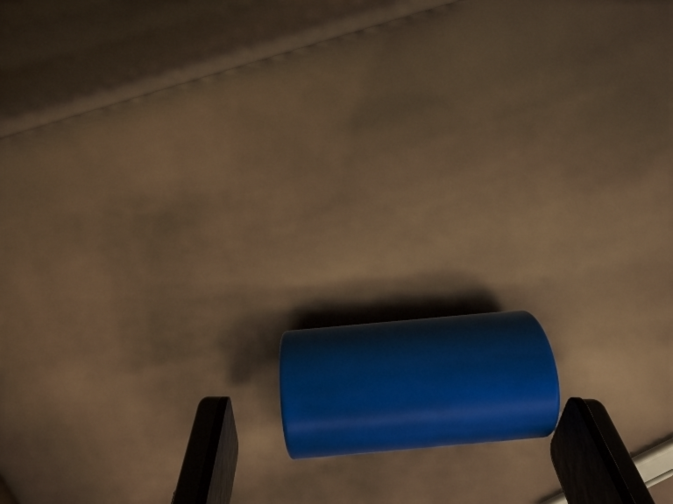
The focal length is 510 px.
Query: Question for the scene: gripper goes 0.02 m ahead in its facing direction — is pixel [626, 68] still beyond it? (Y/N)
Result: Y
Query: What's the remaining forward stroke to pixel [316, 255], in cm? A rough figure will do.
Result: Roughly 2 cm
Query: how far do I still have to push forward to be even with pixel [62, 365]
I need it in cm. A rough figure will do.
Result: Roughly 1 cm
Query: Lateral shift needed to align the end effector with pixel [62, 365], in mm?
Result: 85 mm left
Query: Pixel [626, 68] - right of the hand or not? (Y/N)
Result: Y
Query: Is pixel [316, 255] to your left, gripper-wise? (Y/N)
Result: Y
